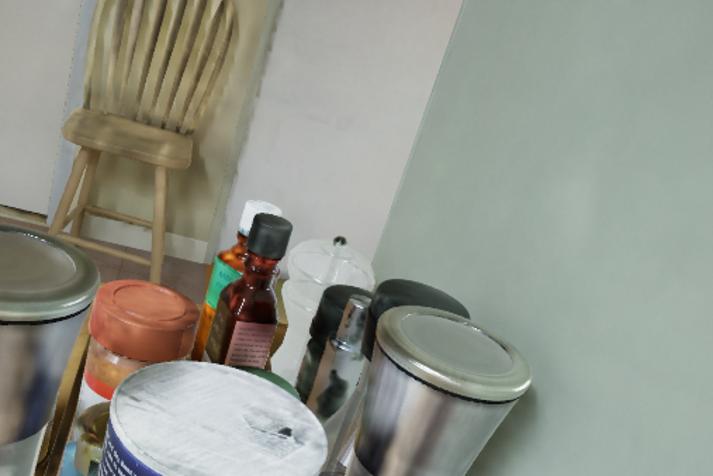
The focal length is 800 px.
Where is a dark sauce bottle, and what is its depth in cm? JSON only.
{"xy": [242, 338], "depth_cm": 52.9}
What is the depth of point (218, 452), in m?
0.294
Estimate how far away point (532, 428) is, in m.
0.351
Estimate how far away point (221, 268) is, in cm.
56.5
